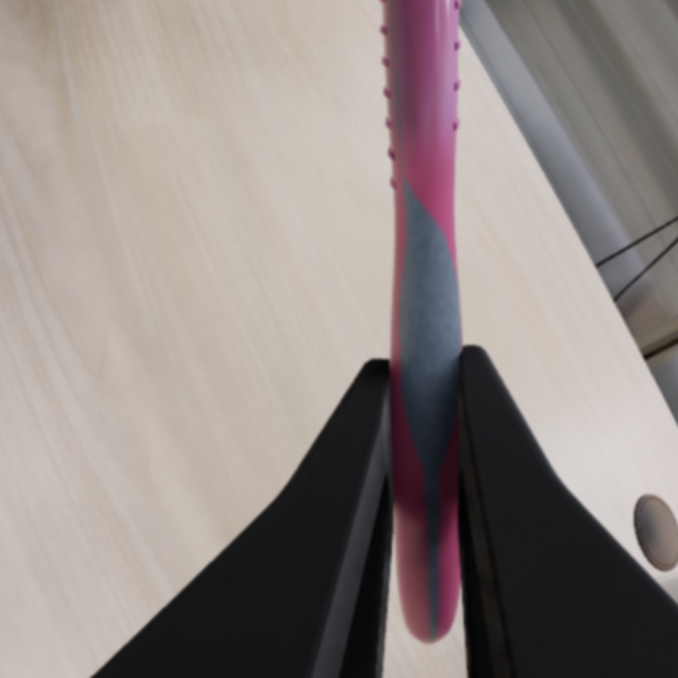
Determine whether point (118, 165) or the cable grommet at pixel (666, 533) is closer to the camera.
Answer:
point (118, 165)
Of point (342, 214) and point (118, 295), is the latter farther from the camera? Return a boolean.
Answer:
false
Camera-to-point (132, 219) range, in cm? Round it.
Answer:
30 cm
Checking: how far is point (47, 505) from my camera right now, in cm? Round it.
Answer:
23 cm
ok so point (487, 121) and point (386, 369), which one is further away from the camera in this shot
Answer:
point (487, 121)
